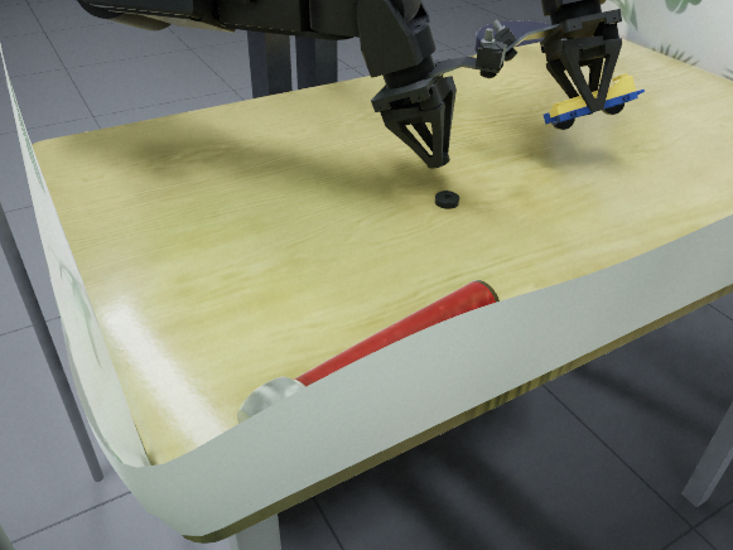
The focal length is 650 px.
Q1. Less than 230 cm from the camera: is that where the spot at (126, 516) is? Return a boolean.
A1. true

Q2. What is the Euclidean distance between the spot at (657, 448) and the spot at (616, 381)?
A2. about 19 cm

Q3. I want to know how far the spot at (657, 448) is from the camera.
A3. about 138 cm

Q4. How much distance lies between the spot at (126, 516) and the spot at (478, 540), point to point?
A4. about 66 cm

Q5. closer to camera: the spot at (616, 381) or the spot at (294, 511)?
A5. the spot at (294, 511)

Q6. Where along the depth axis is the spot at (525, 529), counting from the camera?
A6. about 123 cm

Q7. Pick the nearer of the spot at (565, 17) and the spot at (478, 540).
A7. the spot at (565, 17)

